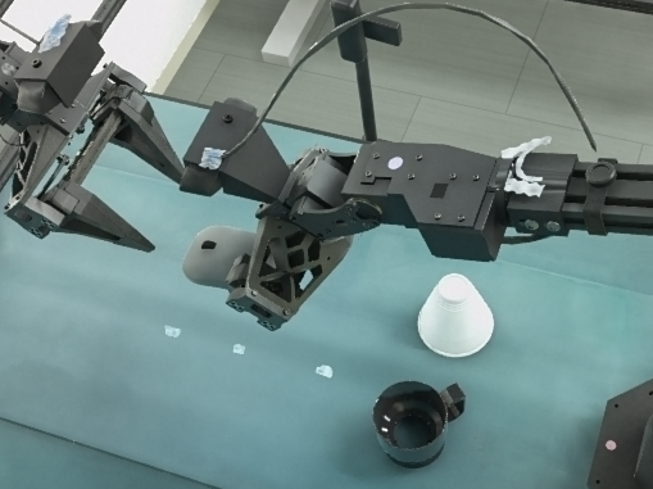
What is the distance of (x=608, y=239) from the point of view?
1.071 meters

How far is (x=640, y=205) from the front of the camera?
1.855 feet

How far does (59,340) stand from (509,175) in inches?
26.10

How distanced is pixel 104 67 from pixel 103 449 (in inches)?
16.57

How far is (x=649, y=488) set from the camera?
33.15 inches

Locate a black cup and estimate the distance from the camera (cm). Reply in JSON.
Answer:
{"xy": [403, 402], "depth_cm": 96.8}

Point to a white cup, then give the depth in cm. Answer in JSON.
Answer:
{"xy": [457, 320], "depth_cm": 97.8}

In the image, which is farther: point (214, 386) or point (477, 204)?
point (214, 386)

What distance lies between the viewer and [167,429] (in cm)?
101.4

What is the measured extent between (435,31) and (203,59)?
564mm

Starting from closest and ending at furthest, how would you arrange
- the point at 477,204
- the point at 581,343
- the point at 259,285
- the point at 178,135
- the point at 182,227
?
the point at 477,204 < the point at 259,285 < the point at 581,343 < the point at 182,227 < the point at 178,135

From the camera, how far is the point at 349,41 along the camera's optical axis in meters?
1.028

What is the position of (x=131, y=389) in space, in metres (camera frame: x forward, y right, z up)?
(1.045, -0.212, -0.158)

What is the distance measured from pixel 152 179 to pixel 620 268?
57.3 centimetres

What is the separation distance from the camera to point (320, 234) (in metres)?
0.698

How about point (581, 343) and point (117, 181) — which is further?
point (117, 181)

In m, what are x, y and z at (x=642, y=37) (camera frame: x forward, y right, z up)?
(2.195, 0.727, 0.476)

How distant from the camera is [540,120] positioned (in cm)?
210.3

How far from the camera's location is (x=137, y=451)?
3.294 ft
